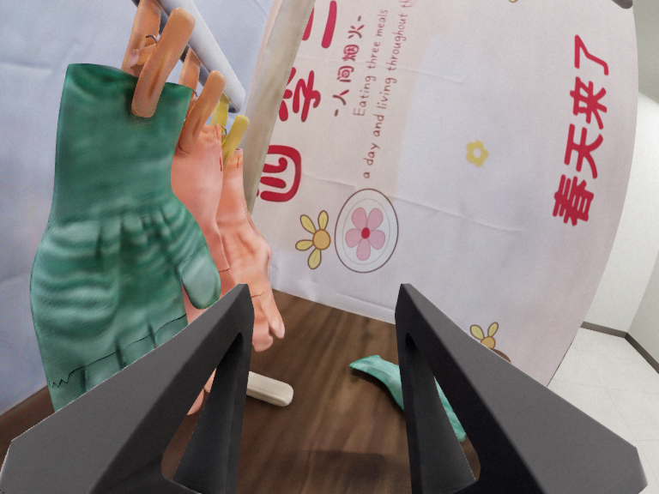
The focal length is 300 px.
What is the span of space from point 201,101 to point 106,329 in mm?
122

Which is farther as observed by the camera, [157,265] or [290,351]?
[290,351]

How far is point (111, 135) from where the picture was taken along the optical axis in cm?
8.7

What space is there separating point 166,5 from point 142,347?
0.168 meters

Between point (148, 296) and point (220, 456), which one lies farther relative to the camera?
point (148, 296)

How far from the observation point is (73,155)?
7.5 cm

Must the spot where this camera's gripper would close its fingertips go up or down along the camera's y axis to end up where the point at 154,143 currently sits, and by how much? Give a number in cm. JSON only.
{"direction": "up", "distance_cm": 6.2}

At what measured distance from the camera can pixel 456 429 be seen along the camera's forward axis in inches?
11.88

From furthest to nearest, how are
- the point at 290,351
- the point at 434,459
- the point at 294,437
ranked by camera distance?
the point at 290,351 > the point at 294,437 > the point at 434,459

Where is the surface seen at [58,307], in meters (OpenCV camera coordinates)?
(-0.105, 0.023, 0.081)

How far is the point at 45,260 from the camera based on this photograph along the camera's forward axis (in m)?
0.075

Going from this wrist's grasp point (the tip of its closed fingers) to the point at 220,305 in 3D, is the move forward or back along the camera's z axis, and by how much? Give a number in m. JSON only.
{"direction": "back", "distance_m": 0.021}

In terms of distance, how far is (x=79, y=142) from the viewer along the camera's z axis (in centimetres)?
7.5

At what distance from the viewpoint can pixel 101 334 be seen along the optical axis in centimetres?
10.5

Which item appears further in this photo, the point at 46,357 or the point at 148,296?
the point at 148,296

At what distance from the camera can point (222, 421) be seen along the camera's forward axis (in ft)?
0.221

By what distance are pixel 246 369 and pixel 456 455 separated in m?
0.065

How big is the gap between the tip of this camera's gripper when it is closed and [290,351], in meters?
0.370

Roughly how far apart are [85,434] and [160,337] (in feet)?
0.445

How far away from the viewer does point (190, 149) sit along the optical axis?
0.485 feet

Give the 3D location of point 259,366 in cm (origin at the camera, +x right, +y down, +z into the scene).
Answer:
(-9.5, 16.3, 38.1)

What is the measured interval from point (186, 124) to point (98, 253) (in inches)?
3.13

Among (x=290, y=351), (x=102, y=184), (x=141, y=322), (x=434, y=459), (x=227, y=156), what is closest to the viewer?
(x=434, y=459)

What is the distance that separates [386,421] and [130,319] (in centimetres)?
31.3

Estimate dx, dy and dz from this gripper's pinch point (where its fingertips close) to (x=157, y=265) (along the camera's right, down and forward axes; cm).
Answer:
(-8.5, -0.7, 4.3)

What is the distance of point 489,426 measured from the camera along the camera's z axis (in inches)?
1.35

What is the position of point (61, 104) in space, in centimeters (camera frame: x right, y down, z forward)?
(-8.9, -4.7, 6.3)
